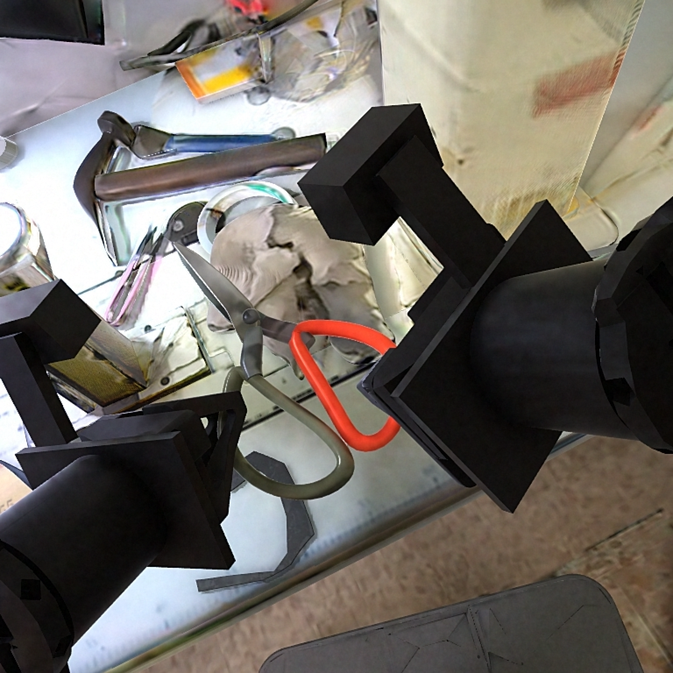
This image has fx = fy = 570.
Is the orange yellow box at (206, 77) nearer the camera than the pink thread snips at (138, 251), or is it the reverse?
pink thread snips
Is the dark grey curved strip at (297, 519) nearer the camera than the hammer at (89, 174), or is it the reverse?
dark grey curved strip
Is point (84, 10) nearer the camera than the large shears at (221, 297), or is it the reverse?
large shears at (221, 297)
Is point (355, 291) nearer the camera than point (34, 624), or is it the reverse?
point (34, 624)
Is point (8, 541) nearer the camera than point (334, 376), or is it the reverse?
point (8, 541)
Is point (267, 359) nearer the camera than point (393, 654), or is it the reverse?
point (267, 359)
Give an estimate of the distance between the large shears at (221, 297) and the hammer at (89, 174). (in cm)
24.0
